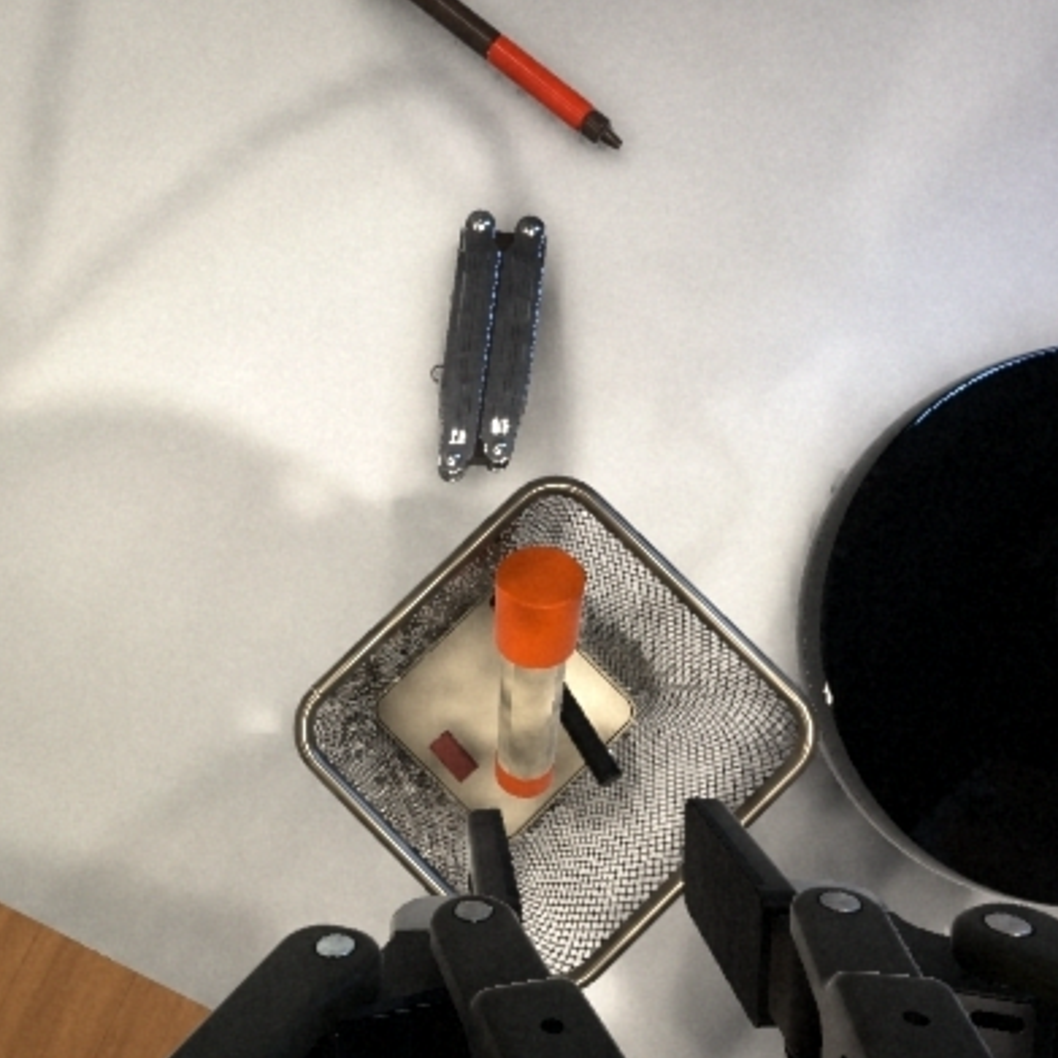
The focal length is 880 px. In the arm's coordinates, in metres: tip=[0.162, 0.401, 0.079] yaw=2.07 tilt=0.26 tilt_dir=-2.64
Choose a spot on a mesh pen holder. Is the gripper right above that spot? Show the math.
Mesh pen holder: at (399, 699)
Where the gripper would land: (519, 770)
Gap right in the picture ≈ -0.040 m
Gap up in the picture ≈ 0.024 m
Picture right, in the arm's axes = (cos(yaw), sin(yaw)) = (cos(2.07), sin(2.07)) = (-0.479, 0.878)
Picture up, in the arm's axes = (-sin(yaw), cos(yaw)) = (-0.878, -0.479)
Move = gap right × picture right + gap up × picture up = -0.040 × (-0.479, 0.878) + 0.024 × (-0.878, -0.479) = (-0.002, -0.047) m
New position = tip + move = (0.162, 0.401) + (-0.002, -0.047) = (0.160, 0.354) m
Length of the move = √((-0.002)² + (-0.047)²) = 0.047 m
Lined up (within 0.02 m)? 0.047 ≥ 0.02, so no
